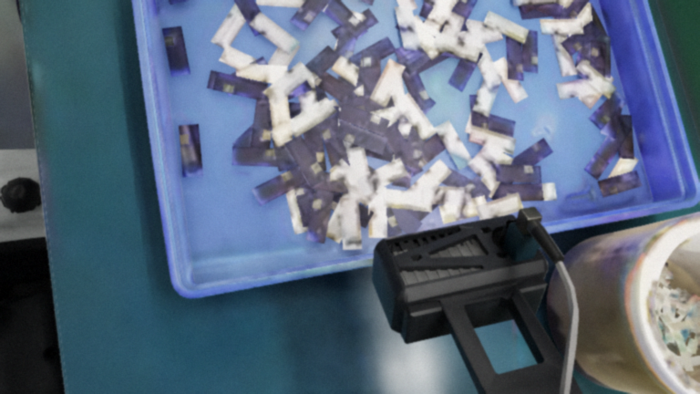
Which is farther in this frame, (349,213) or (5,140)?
(5,140)

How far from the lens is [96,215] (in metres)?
0.325

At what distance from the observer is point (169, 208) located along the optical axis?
29.8cm

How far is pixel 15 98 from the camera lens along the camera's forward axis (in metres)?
1.086

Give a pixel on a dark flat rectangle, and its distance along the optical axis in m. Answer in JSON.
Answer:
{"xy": [518, 174], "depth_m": 0.364}

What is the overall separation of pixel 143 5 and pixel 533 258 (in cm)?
26.2

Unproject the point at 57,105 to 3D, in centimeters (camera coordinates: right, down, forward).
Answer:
(-18.3, -5.7, 33.3)

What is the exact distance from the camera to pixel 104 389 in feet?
1.012

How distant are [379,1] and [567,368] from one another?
286 mm

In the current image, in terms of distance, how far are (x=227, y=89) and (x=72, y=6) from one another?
116 millimetres

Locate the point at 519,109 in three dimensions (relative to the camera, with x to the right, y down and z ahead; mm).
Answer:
(120, -62, 378)

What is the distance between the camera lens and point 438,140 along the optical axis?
1.186 feet

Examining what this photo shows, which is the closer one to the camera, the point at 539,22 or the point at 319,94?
the point at 319,94

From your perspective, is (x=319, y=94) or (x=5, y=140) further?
(x=5, y=140)

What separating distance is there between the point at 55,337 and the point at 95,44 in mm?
598

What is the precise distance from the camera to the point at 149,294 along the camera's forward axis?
1.056 ft

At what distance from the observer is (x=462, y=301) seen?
0.684ft

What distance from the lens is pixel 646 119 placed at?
0.379 metres

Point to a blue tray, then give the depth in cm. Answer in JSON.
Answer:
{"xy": [206, 209], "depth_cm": 32.7}
